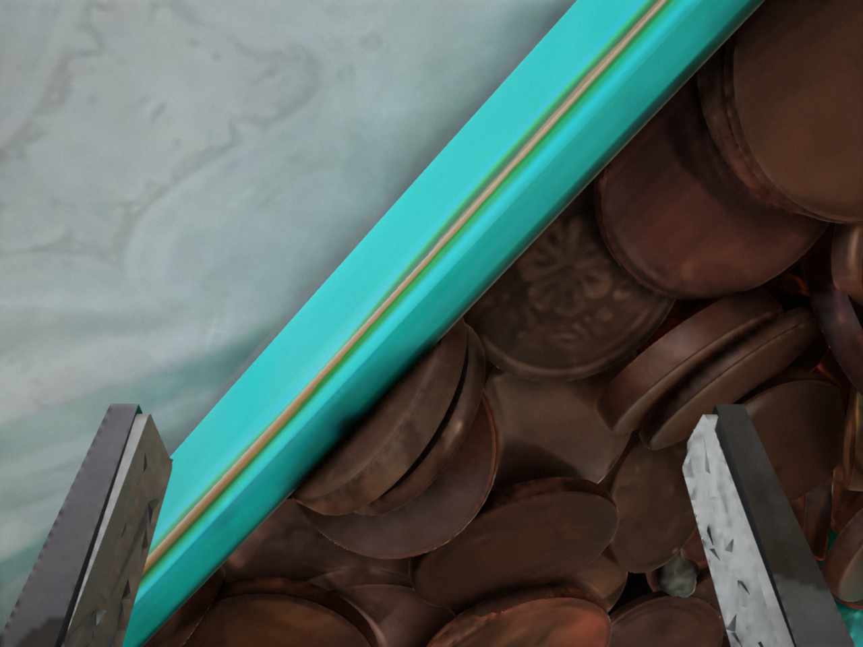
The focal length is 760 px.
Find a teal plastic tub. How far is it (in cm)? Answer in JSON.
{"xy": [575, 121], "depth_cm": 18.5}
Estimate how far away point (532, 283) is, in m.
0.241
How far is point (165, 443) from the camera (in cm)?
31.8
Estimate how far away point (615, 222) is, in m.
0.230
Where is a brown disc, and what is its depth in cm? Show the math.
Location: (746, 352)
Opposite edges: (640, 439), (815, 316)
Apparent span = sqrt((815 - 640)^2 + (439 - 316)^2) = 214 px
Physical span ≈ 7.4 cm
Distance = focal length * physical span / apparent span = 760 * 7.4 / 214 = 26.3 cm
